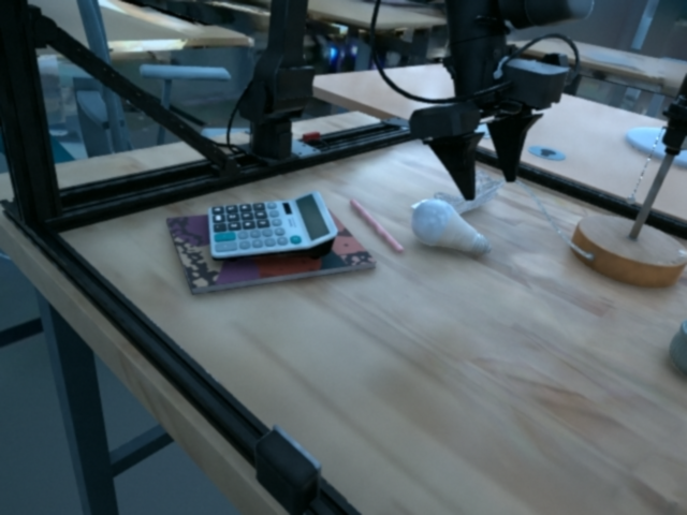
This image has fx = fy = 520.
Q1. What is the distance between the camera and the white lightbulb at (x=441, y=227)?
A1. Around 0.645 m.

Q2. Please report the distance between the lens and the lamp stand at (x=603, y=240).
A2. Around 0.680 m.

Q3. which one is more distant the point at (x=434, y=90) or the pink stick at (x=392, y=243)
A3. The point at (x=434, y=90).

Q4. Verify: the point at (x=608, y=412) has smaller depth from the camera than the point at (x=213, y=266).
A4. Yep.

Q5. Camera-wise, the point at (x=637, y=258) or the point at (x=268, y=249), which is closer?
A5. The point at (x=268, y=249).

